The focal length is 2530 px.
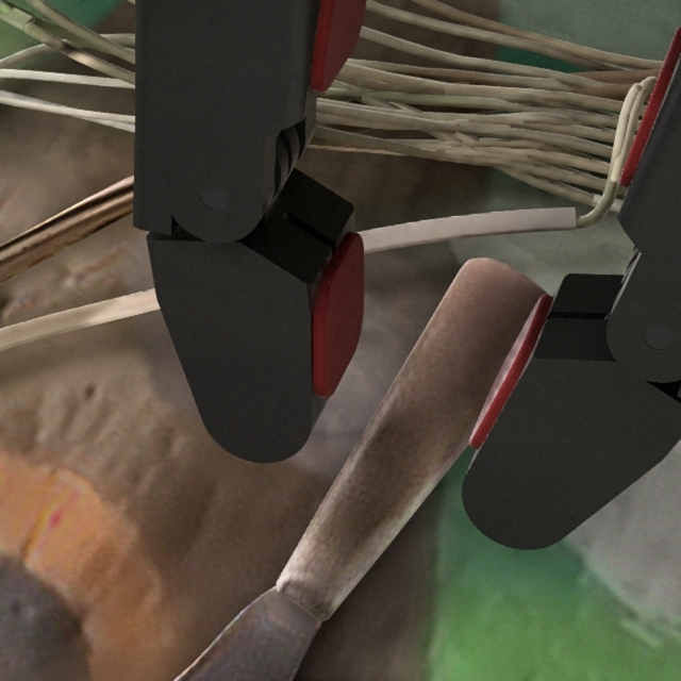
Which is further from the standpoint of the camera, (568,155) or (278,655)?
(568,155)

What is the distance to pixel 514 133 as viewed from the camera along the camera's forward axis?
61.1cm

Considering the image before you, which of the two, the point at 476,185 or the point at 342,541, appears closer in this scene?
the point at 342,541

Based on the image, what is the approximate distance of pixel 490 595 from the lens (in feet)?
1.912

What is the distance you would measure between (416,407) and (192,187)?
0.088 m

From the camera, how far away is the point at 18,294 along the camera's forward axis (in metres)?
0.612

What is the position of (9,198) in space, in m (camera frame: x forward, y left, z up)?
(0.622, 0.081, 0.035)

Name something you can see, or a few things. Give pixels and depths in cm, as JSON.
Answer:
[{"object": "knife", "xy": [488, 315], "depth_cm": 58.1}]

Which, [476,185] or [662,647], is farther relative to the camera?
[476,185]

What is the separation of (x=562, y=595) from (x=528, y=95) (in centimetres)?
12.2

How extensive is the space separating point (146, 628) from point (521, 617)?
0.282 feet

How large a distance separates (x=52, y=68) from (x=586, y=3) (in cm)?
13.6

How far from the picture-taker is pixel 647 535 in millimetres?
588

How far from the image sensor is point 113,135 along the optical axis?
2.062ft

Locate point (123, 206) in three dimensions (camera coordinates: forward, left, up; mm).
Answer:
(594, 51, 31)

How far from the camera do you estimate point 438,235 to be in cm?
60.4

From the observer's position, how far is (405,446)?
574mm

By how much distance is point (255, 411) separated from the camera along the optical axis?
544 millimetres
